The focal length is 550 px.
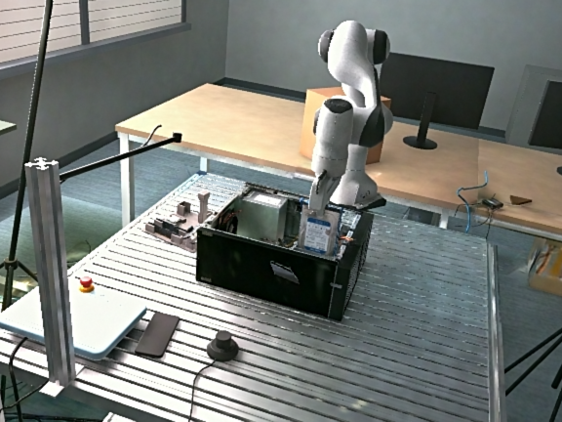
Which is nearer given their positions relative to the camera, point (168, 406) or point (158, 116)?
point (168, 406)

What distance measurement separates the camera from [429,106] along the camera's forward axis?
10.009 feet

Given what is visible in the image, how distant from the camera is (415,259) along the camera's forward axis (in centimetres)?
182.7

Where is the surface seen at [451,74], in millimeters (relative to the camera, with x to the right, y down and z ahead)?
(930, -743, 2974)

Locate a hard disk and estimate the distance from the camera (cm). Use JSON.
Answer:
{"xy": [316, 232], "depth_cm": 147.1}

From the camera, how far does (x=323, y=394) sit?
1.25m

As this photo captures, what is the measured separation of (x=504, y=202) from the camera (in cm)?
252.2

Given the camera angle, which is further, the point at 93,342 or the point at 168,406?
the point at 93,342

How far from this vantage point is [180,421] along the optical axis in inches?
44.94

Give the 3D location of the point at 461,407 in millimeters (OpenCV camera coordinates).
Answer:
(415, 451, 1249)

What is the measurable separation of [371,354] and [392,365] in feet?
0.21

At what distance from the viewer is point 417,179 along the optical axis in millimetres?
2666

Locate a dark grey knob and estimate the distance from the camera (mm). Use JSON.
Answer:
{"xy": [221, 344], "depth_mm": 1306}

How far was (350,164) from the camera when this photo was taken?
2003 mm

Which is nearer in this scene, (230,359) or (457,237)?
(230,359)

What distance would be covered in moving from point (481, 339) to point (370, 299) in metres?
0.32

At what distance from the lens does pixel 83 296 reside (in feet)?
4.60

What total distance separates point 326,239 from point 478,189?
1.45 metres

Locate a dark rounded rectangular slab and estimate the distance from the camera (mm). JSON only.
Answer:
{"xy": [158, 336], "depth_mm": 1351}

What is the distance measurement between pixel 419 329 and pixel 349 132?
0.58m
